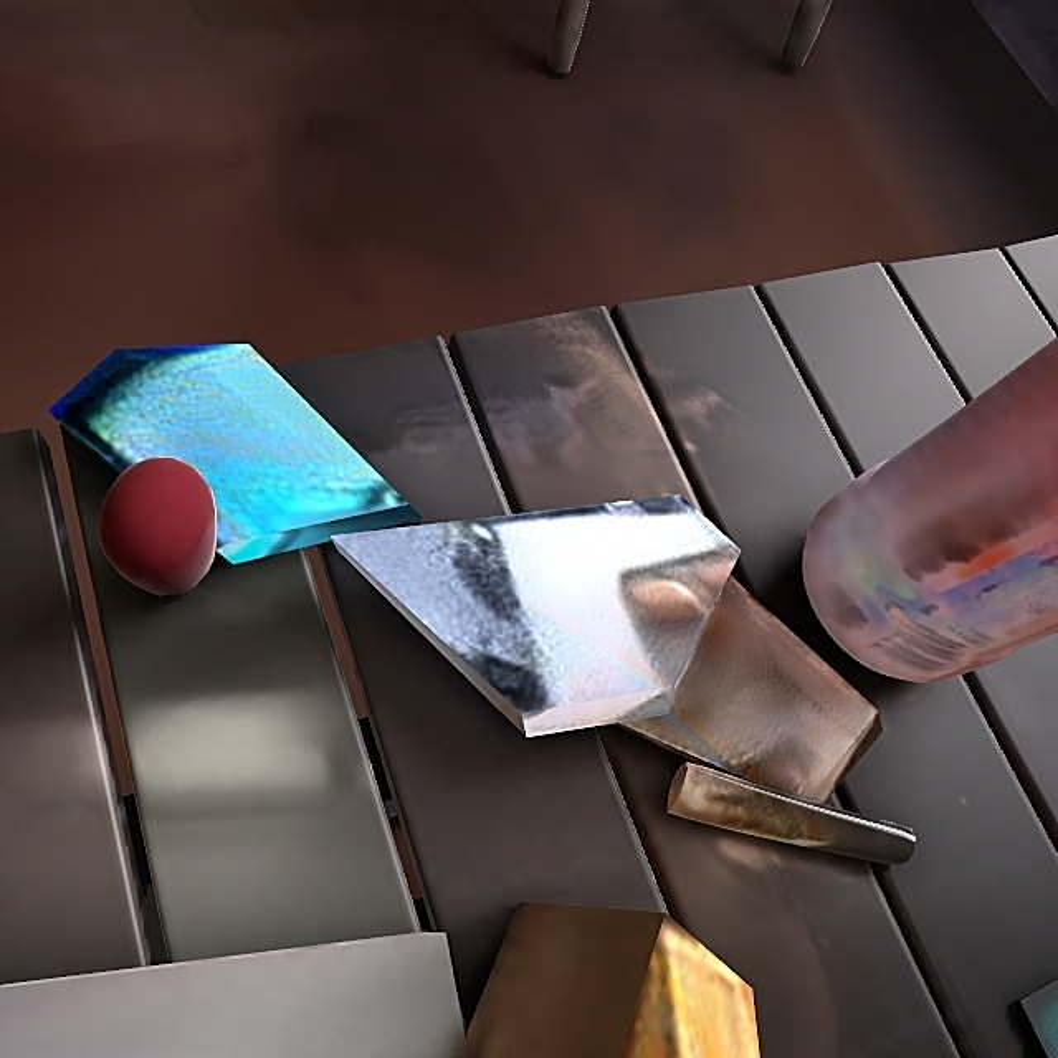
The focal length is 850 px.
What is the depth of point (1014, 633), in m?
0.205
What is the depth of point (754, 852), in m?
0.224
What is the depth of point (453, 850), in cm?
20.9
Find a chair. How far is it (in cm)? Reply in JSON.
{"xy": [564, 38], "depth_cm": 97.2}
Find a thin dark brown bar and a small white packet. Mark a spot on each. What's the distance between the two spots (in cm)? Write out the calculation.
Thin dark brown bar: pixel (852, 835), depth: about 22.2 cm
Small white packet: pixel (640, 576), depth: about 22.7 cm
Offset across the image: about 8.7 cm
Depth offset = 22.7 - 22.2 = 0.5 cm
Total distance = sqrt(offset across the image^2 + depth offset^2) = sqrt(8.7^2 + 0.5^2) = 8.7 cm
